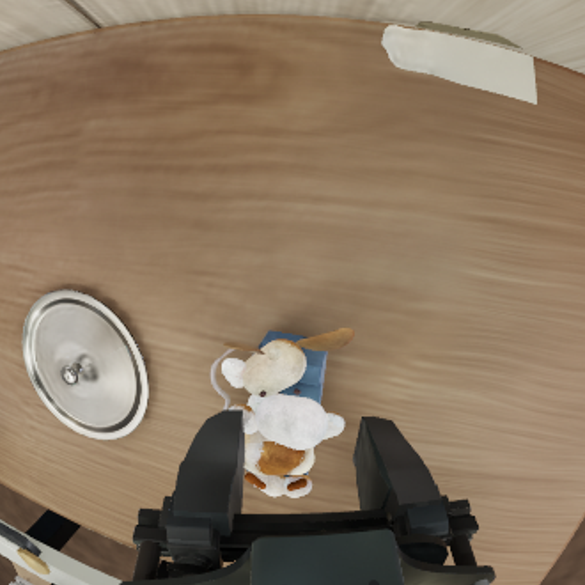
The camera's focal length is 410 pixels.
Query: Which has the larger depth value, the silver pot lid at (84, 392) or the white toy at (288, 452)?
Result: the silver pot lid
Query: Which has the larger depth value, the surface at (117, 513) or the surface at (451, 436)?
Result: the surface at (117, 513)
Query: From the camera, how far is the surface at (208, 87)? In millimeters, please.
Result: 175 millimetres
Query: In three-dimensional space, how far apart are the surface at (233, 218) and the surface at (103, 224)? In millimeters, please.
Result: 73 millimetres
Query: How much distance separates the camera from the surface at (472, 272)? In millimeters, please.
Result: 174 millimetres
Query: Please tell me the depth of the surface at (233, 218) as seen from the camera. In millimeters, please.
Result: 188 millimetres
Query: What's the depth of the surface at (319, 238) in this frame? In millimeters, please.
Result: 183 millimetres
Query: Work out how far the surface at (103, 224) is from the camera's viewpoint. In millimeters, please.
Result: 201 millimetres
